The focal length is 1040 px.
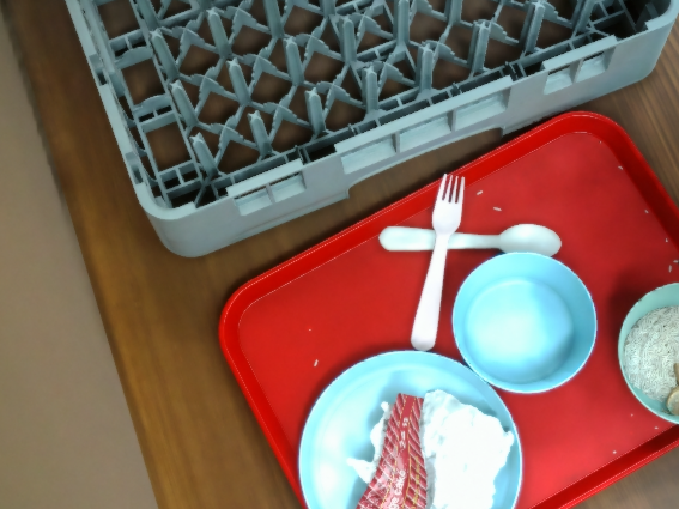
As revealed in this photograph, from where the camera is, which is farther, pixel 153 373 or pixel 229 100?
pixel 229 100

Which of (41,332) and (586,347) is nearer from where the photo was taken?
(41,332)

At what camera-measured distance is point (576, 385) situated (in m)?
0.90

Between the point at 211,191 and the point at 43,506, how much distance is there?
402mm

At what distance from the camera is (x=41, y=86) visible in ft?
3.28

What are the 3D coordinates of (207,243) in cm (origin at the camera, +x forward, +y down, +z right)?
(92.8, -1.0, -11.7)

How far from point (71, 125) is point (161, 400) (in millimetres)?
277

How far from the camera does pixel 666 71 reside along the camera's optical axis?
0.98 metres

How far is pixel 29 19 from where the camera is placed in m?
1.02

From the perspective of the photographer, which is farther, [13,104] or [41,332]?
[13,104]

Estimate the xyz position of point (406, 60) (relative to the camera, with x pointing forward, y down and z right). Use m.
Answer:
(0.983, -0.183, 0.063)

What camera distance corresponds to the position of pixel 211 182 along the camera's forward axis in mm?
948

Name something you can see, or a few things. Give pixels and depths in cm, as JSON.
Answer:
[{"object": "red wrapper", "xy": [400, 462], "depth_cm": 85.8}, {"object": "light blue bowl", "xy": [499, 337], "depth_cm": 91.1}, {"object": "gray dishwasher rack", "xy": [213, 225], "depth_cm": 89.6}, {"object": "white paper napkin", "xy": [459, 428], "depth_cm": 86.8}, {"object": "white spoon", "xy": [509, 237], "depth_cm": 93.1}]

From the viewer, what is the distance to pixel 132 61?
98.4 centimetres

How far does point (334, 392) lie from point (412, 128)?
23.7cm

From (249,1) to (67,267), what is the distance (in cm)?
30.9

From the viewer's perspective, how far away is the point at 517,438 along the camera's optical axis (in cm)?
86.8

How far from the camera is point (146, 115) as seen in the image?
988mm
